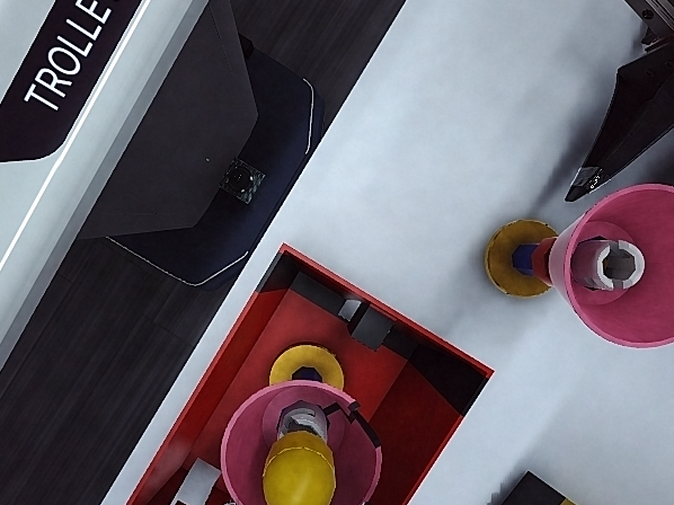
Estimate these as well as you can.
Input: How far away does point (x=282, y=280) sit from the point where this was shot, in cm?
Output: ~20.4 cm
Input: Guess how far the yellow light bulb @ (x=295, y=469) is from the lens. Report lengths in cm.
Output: ~12.4 cm
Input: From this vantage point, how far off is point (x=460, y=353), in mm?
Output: ~178 mm
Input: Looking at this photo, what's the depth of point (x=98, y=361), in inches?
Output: ~34.4 in
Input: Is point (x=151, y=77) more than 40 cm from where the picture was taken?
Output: no
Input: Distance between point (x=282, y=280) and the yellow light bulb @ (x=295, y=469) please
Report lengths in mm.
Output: ~103 mm
